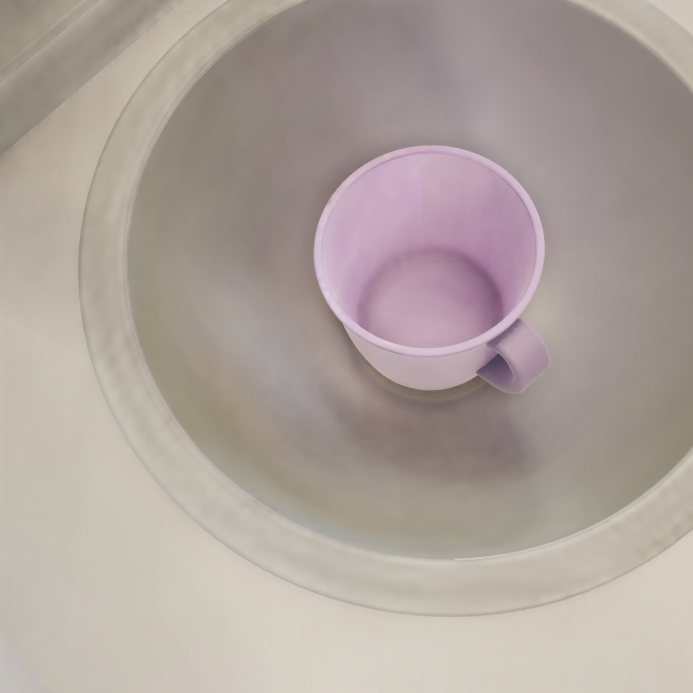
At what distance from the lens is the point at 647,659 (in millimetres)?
161

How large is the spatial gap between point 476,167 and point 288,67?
0.059 metres

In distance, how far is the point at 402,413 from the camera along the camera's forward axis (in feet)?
0.759

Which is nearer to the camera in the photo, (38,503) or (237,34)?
(38,503)

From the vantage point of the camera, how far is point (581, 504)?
187 mm

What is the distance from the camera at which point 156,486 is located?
0.173 metres

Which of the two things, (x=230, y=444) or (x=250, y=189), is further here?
(x=250, y=189)

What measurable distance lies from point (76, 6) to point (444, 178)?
9.5cm

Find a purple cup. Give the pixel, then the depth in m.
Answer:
[397,227], 0.227 m

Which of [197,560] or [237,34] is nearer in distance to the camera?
[197,560]

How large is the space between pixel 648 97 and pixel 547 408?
8.4 cm

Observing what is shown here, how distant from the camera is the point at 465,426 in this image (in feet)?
0.750

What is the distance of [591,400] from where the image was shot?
0.715ft

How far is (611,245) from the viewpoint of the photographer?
0.746ft

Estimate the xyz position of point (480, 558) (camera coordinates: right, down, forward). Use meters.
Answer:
(0.027, 0.043, 0.166)

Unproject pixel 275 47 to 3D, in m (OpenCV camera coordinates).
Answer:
(-0.018, -0.076, 0.211)

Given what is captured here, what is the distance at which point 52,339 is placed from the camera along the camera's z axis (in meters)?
0.183

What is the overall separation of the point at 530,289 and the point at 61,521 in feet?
0.367
